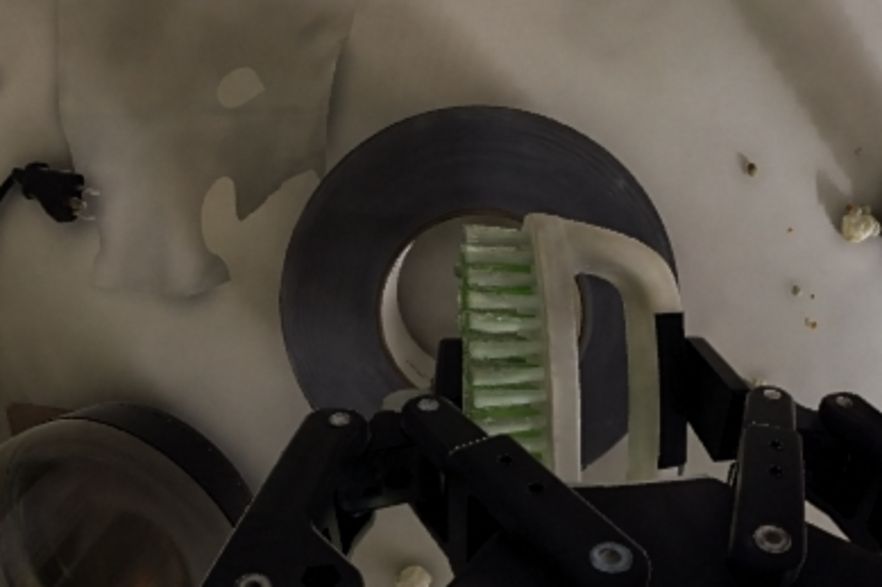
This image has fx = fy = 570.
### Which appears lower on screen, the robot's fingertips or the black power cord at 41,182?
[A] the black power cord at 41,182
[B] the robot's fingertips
B

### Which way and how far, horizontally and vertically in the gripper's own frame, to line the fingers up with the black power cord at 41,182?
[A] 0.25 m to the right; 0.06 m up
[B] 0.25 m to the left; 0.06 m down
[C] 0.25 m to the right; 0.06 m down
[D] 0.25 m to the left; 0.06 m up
D

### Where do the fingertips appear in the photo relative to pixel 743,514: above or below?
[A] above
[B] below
A

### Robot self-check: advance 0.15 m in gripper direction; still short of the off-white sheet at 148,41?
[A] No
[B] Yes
A

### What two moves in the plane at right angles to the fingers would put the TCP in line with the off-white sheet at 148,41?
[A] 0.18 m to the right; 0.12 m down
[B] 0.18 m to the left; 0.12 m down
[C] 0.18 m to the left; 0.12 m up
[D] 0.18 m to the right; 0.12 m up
C

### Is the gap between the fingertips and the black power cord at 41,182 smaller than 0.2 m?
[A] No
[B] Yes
A

